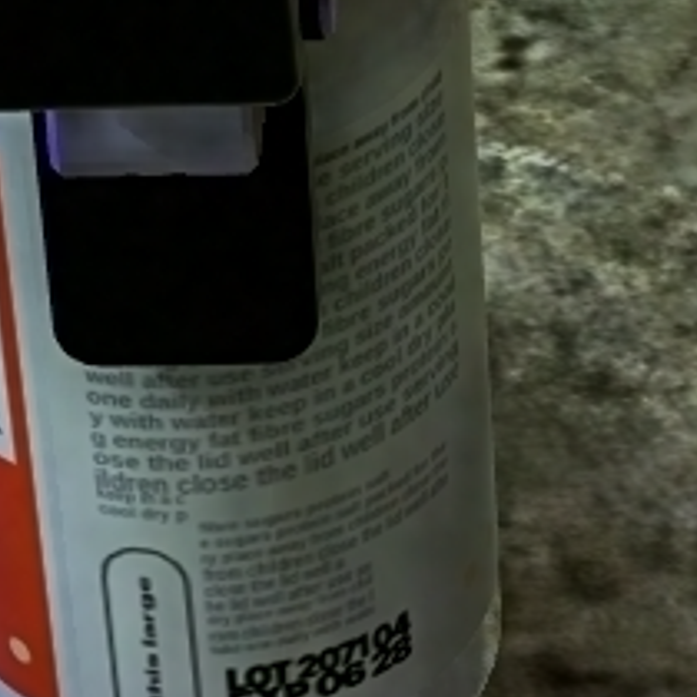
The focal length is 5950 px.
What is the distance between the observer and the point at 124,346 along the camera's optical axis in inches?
19.30

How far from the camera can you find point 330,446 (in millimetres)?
509

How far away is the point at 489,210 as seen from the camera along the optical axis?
912 millimetres

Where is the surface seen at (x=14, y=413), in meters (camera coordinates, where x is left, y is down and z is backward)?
(0.029, 0.006, -0.509)

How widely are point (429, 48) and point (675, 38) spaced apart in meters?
0.453

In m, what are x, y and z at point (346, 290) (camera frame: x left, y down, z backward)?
(0.000, -0.005, -0.500)

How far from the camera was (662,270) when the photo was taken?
898 millimetres

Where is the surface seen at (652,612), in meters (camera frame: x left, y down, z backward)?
(-0.043, 0.037, -0.838)

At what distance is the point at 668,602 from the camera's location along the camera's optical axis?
2.755 feet

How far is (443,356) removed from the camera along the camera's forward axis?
0.515 meters

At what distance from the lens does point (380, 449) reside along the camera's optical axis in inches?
20.19

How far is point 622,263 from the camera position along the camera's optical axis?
900 mm

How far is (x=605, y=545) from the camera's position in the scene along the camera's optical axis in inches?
33.46
